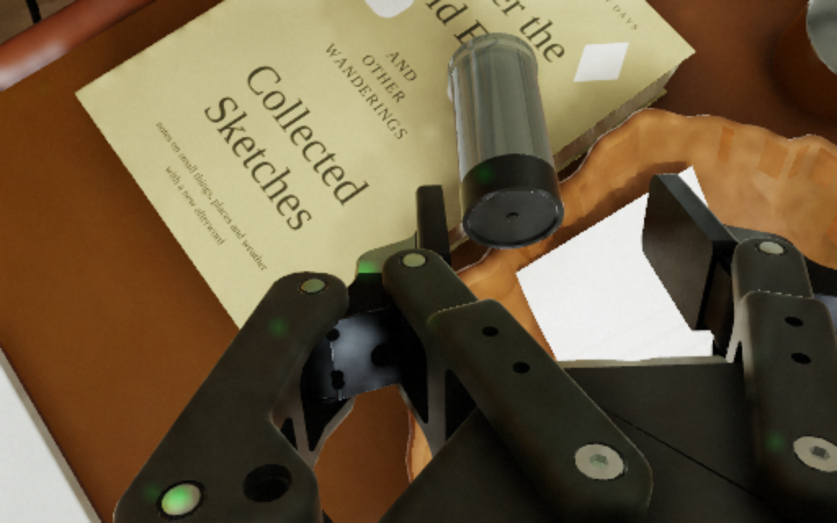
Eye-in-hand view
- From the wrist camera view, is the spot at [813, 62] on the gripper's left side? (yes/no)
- no
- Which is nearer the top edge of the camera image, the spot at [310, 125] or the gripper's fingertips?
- the spot at [310, 125]
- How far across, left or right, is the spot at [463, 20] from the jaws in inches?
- left by 0.4in
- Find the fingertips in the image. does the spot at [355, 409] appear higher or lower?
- lower
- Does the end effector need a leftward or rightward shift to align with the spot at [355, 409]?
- left
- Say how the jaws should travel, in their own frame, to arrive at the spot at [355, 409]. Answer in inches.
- left by 2.2in, down by 4.2in and forward by 1.7in
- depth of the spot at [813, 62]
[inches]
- roughly 10.8in
